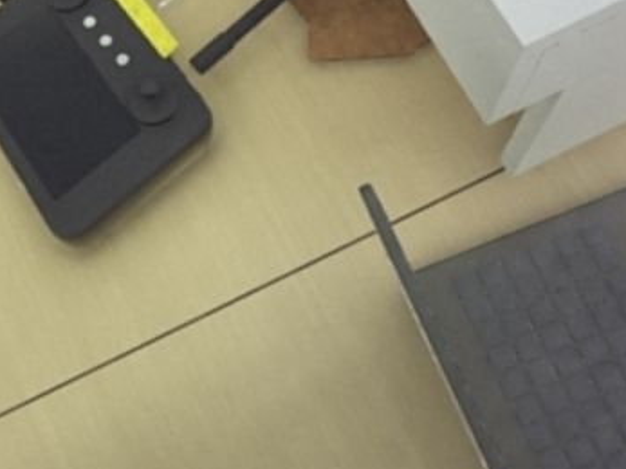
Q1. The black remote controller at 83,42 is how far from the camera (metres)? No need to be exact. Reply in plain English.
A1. Estimated at 0.68 metres.

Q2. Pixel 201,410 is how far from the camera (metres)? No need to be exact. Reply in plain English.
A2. Estimated at 0.65 metres.

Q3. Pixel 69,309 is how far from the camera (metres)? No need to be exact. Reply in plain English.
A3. Estimated at 0.66 metres.

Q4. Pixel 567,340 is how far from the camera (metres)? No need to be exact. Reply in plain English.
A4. Estimated at 0.65 metres.

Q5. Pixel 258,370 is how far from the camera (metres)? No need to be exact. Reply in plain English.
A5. Estimated at 0.66 metres.

